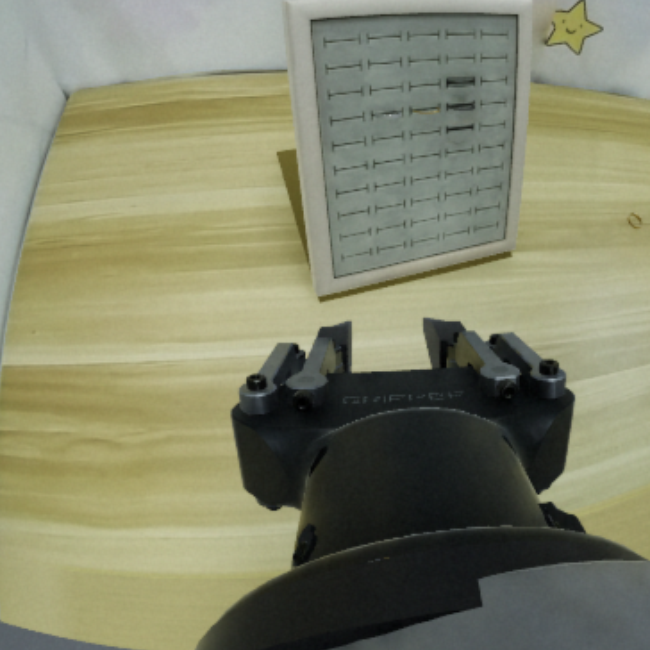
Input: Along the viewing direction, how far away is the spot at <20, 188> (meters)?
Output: 0.411 m.
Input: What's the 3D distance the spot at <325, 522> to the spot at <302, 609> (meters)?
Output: 0.032 m.
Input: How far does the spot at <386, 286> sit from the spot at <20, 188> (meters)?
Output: 0.384 m.
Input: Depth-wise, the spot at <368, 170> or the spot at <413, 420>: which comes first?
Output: The spot at <413, 420>.
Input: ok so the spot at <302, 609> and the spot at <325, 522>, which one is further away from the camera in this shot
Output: The spot at <325, 522>.
